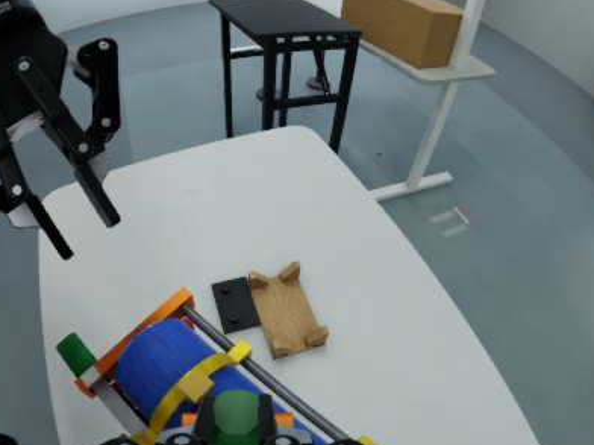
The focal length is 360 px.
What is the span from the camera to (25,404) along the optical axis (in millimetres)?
898

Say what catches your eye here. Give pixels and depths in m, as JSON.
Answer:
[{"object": "tank", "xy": [159, 350], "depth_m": 0.193}, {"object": "carton", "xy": [409, 31], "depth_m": 1.175}, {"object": "cradle", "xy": [270, 311], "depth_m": 0.475}, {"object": "black table", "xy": [308, 17], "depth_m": 1.249}]

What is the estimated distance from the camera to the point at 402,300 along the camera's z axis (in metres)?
0.52

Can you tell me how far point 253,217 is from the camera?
0.59 metres

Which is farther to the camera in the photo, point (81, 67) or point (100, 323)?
point (100, 323)

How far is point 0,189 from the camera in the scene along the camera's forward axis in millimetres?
134

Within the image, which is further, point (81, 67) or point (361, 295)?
point (361, 295)

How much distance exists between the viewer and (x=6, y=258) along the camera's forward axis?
1.30m

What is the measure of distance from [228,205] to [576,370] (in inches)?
67.90

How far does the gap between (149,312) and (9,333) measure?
3.819 ft

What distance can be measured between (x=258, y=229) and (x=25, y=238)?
1485 millimetres

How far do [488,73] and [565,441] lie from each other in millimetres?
1607

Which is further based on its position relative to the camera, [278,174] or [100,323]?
[278,174]

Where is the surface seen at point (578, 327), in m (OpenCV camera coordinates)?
(1.456, 0.473, 1.397)

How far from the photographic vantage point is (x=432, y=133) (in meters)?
1.53

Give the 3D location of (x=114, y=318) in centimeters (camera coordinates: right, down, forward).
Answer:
(-25.3, 13.1, 44.1)

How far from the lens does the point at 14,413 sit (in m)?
0.86

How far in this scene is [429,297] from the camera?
1.726ft
